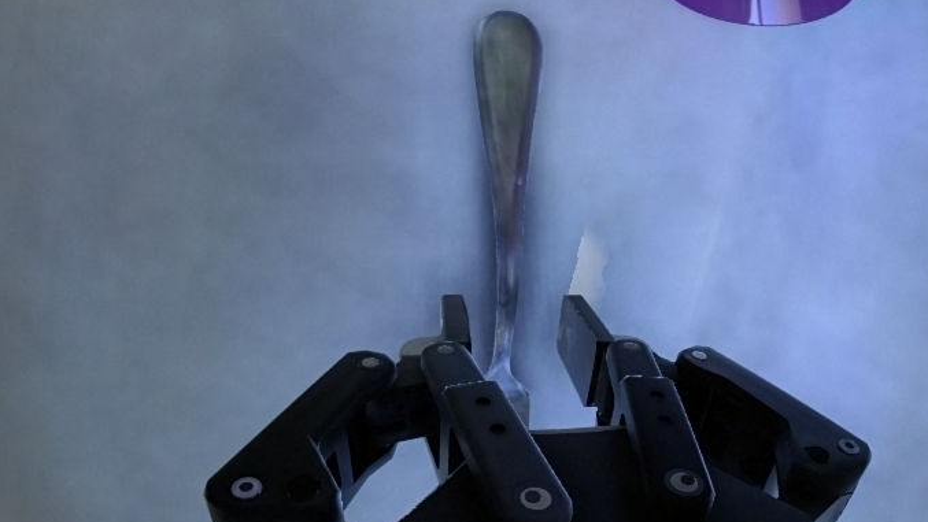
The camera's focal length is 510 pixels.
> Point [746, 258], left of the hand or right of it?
Right
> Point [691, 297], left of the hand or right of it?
Right
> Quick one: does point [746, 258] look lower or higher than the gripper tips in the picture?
Higher
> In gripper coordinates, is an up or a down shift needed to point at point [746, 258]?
Up
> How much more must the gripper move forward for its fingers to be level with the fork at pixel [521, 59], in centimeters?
2.7 centimeters
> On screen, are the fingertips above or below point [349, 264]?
Below
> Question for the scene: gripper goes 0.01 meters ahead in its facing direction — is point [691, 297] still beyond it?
Yes
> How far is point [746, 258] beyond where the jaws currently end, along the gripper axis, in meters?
0.020 meters
